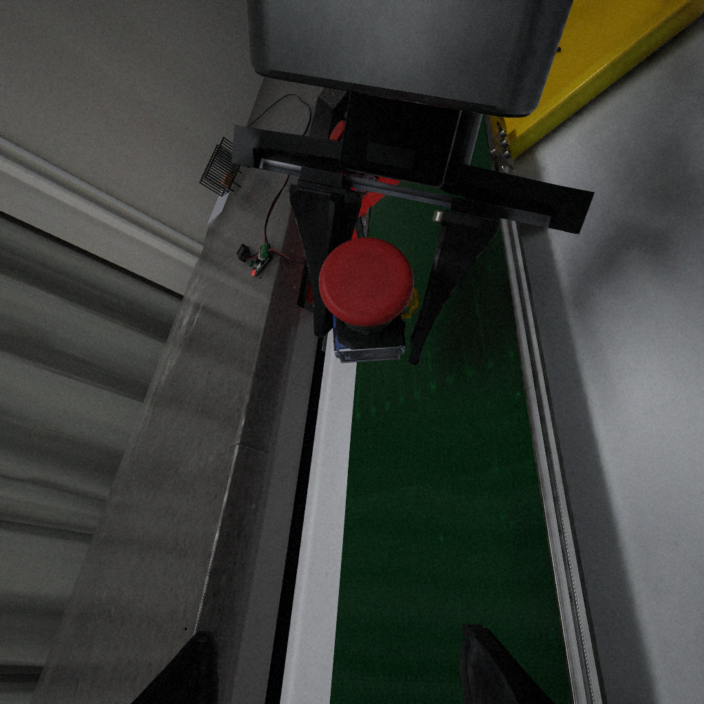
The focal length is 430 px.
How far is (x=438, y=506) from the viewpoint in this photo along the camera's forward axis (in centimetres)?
23.8

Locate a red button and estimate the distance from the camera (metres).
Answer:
(366, 295), 0.161 metres

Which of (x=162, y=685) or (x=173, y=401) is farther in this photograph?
(x=173, y=401)

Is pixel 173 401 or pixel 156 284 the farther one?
pixel 156 284

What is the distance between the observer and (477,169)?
16.7 cm

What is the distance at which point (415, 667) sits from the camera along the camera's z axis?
211 mm

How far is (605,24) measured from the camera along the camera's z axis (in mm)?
383

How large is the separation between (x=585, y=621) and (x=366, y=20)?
0.740 feet

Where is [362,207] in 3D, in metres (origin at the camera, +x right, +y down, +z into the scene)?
(0.016, -0.218, 0.646)

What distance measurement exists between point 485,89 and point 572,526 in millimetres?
188

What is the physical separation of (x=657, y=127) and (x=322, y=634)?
47.3 centimetres

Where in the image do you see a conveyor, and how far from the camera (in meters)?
[565, 556], 0.189 meters

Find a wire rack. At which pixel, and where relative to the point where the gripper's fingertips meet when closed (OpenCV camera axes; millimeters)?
[236,171], offset (-283, -522, 948)

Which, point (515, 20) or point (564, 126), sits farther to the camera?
point (564, 126)

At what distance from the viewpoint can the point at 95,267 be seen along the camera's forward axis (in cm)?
99.3

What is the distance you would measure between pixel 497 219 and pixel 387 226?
0.243 meters

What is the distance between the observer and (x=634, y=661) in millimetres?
199

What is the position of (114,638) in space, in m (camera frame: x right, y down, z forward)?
(-0.273, 0.329, 0.490)

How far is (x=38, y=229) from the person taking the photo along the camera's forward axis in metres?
1.307

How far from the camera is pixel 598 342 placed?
0.274 m
